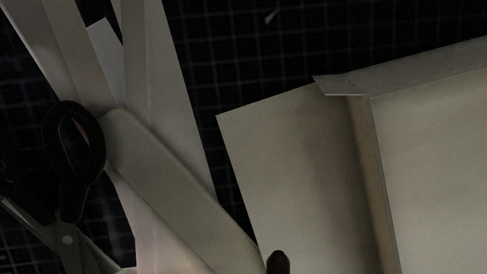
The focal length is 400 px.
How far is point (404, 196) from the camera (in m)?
0.202
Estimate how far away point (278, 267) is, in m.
0.082
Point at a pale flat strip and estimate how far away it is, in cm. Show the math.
Pixel: (244, 267)
Edges: (171, 228), (208, 192)
Span in pixels = sqrt((208 - 171)^2 + (228 - 192)^2) = 52 px
Real span: about 2.5 cm
Distance = focal length * real span / span in pixels = 400 * 2.5 / 52 = 19.2 cm
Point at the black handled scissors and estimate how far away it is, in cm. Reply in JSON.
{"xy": [22, 188], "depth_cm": 17.2}
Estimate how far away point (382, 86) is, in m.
0.149
